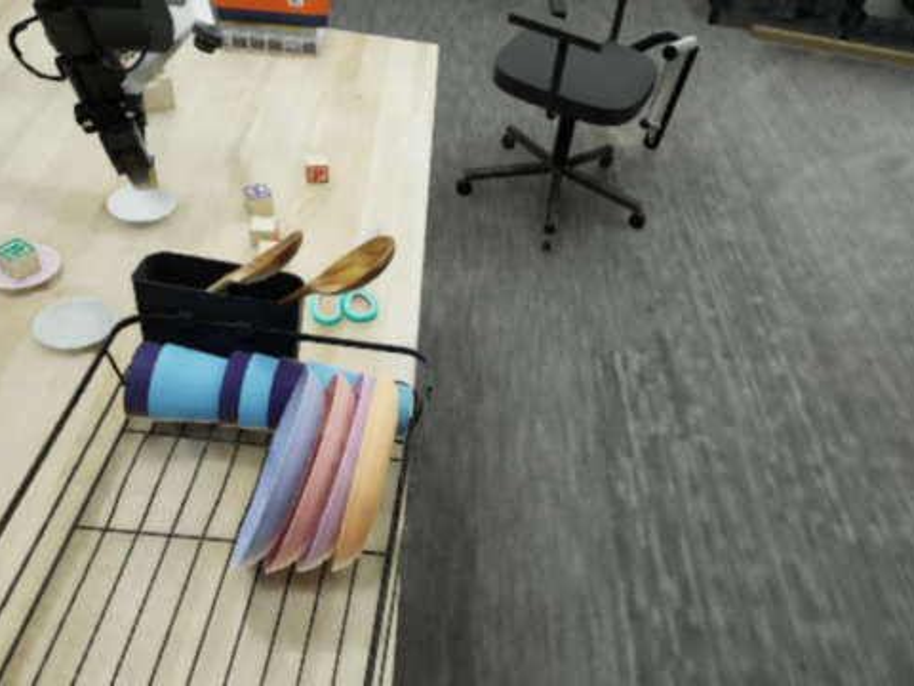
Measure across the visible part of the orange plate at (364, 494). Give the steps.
Real size ≈ 15.0 cm
Edges: (349, 563), (392, 381)
Size in the image = √((392 - 349)² + (563 - 381)²) = 187 px
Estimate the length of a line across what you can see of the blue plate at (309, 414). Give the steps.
Real size ≈ 15.2 cm
Edges: (251, 563), (317, 377)
Size in the image = √((317 - 251)² + (563 - 377)²) = 197 px
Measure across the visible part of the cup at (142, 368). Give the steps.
Real size ≈ 7.3 cm
Edges: (133, 419), (148, 341)
Size in the image = √((148 - 133)² + (419 - 341)²) = 79 px
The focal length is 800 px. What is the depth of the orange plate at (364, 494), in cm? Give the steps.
Distance = focal length · real size / size in the image = 800 · 15.0 / 187 = 64.2 cm
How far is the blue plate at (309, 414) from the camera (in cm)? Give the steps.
Distance = focal length · real size / size in the image = 800 · 15.2 / 197 = 61.7 cm
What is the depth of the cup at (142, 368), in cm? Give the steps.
Distance = focal length · real size / size in the image = 800 · 7.3 / 79 = 73.9 cm
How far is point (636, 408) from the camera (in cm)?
211.9
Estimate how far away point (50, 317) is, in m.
0.863
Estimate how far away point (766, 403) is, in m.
2.227
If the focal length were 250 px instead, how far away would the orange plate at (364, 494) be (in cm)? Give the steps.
Distance = focal length · real size / size in the image = 250 · 15.0 / 187 = 20.1 cm
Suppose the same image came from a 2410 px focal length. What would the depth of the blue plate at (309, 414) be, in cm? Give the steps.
Distance = focal length · real size / size in the image = 2410 · 15.2 / 197 = 185.9 cm
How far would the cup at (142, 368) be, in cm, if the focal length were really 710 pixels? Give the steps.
Distance = focal length · real size / size in the image = 710 · 7.3 / 79 = 65.6 cm
